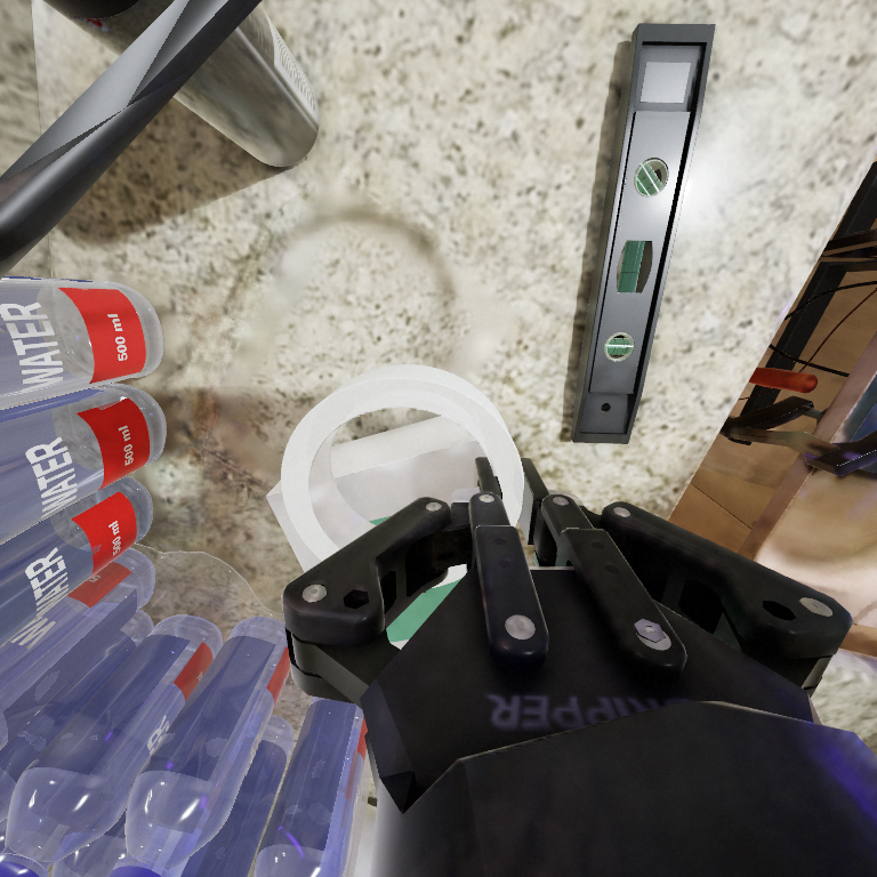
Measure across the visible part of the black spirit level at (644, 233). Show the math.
Physical size ≈ 4.2 cm
Opposite edges: (600, 226), (674, 238)
Size in pixels = √((674 − 600)² + (238 − 226)²) = 75 px
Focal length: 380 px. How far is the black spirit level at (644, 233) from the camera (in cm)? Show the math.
Depth = focal length × physical size / size in pixels = 380 × 4.2 / 75 = 21.3 cm
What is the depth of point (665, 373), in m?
0.262
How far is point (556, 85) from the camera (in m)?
0.209
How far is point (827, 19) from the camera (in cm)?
19.7
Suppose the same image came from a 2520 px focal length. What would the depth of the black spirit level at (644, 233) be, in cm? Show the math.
Depth = focal length × physical size / size in pixels = 2520 × 4.2 / 75 = 141.1 cm
